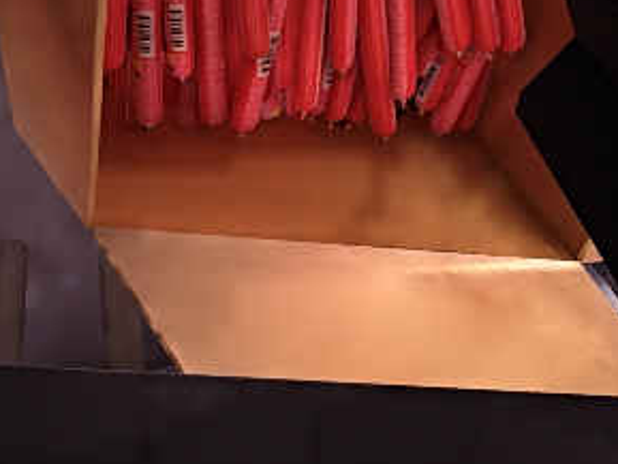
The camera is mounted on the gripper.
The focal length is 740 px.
Prompt: Find the depth of pixel 206,285. In cm, please. Tell me briefly.
Response: The camera is 35.7 cm from pixel 206,285.

Prompt: Estimate the real-world distance between the red sausage at 338,11 and pixel 22,45. In cm, please. Tell me briefly.
Response: Straight line: 19.5 cm.

Prompt: what is distance of the red sausage at 338,11 to the camera
In cm, please. Tell me briefly.
Response: 45.6 cm or so.

